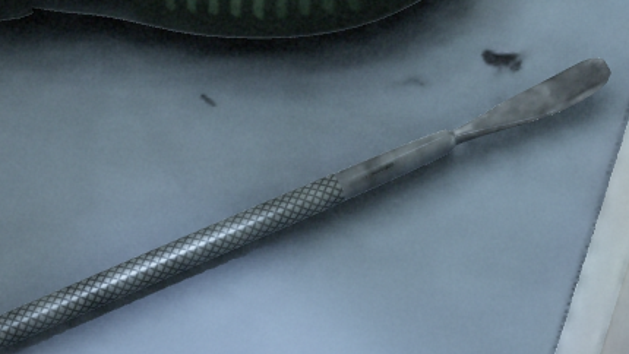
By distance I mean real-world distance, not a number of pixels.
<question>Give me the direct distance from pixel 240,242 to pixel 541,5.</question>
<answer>6.2 cm</answer>
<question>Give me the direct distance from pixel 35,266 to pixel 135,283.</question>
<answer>1.8 cm</answer>
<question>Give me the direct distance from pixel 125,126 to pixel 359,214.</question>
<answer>4.1 cm</answer>
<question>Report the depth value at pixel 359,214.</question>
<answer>67.7 cm</answer>
